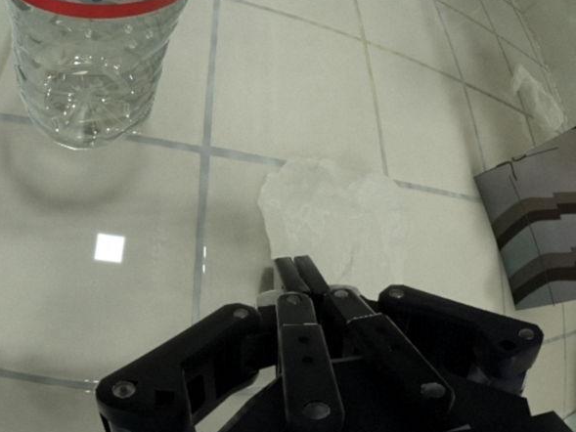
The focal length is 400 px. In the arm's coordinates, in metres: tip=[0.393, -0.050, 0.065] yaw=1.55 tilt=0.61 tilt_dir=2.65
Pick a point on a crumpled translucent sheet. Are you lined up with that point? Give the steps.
Crumpled translucent sheet: pixel (546, 116)
Where the gripper would land if it went straight down: (281, 281)
Error right in the picture ≈ 0.324 m
Error up in the picture ≈ 0.138 m
Picture right, in the arm's axes = (cos(yaw), sin(yaw)) = (cos(1.55), sin(1.55)) = (0.021, 1.000)
Picture up, in the arm's axes = (-sin(yaw), cos(yaw)) = (-1.000, 0.021)
Move = error right × picture right + error up × picture up = 0.324 × (0.021, 1.000) + 0.138 × (-1.000, 0.021) = (-0.131, 0.327) m
New position = tip + move = (0.393, -0.050) + (-0.131, 0.327) = (0.262, 0.277) m
Distance to move = √((-0.131)² + 0.327²) = 0.352 m
Lined up (within 0.02 m)? 0.352 ≥ 0.02, so no
